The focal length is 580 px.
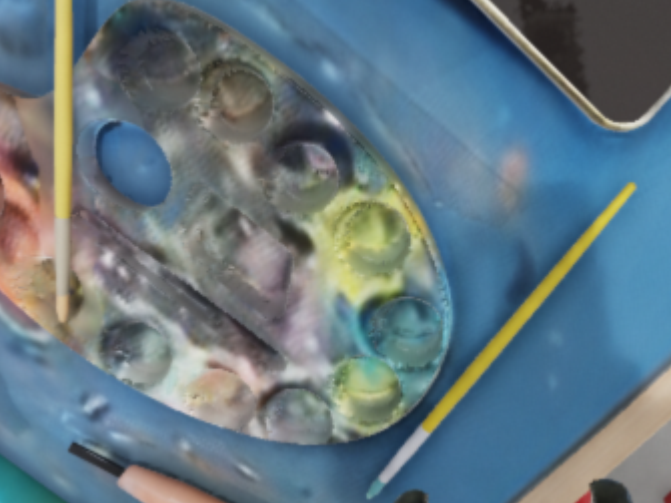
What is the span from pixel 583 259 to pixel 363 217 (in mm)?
83

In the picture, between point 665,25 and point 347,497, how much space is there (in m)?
0.229

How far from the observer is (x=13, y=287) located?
0.274 m

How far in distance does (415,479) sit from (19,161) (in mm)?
196

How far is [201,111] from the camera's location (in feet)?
0.725

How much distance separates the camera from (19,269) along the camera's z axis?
0.271 metres

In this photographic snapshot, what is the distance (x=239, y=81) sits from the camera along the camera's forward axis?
0.710ft

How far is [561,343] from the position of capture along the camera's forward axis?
0.693 ft

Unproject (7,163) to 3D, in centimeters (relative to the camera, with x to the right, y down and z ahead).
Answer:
(-11.4, -3.5, 25.3)

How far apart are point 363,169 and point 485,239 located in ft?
0.168

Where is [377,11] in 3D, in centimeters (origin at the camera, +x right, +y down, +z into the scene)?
(1.5, -8.2, 19.4)

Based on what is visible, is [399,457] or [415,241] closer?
[415,241]

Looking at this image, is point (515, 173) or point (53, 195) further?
point (53, 195)

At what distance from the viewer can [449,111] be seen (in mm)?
196

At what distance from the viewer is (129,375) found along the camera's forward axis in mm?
273

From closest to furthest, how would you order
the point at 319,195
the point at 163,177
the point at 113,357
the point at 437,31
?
the point at 437,31, the point at 319,195, the point at 163,177, the point at 113,357

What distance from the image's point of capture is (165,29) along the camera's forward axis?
0.698 ft
